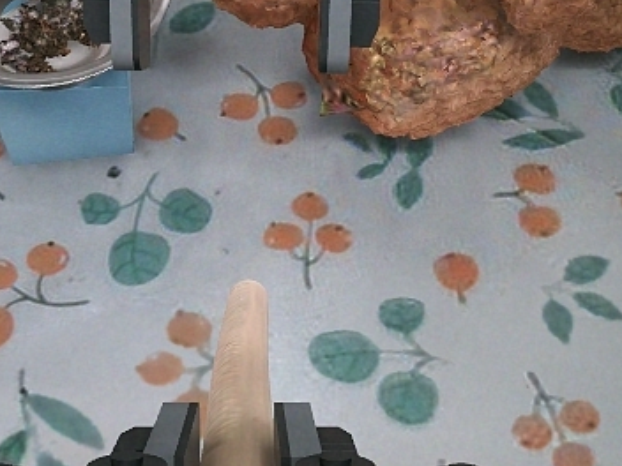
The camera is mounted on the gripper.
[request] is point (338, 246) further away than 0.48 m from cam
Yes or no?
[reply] Yes.
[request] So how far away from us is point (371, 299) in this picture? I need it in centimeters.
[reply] Depth: 60.0 cm.
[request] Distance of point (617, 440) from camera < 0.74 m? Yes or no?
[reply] Yes.
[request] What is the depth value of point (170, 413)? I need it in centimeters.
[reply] Depth: 19.5 cm.
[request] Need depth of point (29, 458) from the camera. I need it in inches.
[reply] That's 21.3 in.
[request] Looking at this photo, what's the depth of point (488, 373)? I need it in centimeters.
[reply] Around 58.0 cm.
